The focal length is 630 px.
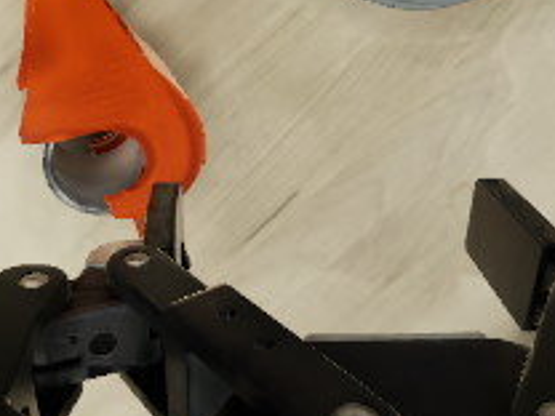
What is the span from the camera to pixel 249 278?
1.086ft

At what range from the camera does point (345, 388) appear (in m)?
0.082

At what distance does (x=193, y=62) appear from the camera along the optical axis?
0.264 m

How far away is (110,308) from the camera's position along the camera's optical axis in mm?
113

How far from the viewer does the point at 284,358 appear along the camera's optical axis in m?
0.087

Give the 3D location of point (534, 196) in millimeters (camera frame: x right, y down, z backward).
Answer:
(146, -6, -375)

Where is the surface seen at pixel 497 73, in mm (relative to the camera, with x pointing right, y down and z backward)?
(107, -66, -323)

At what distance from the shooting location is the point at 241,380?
85 millimetres

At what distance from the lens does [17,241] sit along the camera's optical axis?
0.898 ft

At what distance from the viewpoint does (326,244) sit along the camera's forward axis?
33.8 centimetres

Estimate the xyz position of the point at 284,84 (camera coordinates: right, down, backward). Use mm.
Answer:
(2, -55, -284)

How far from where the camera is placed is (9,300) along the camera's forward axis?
104 millimetres

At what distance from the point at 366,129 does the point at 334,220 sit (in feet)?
0.166
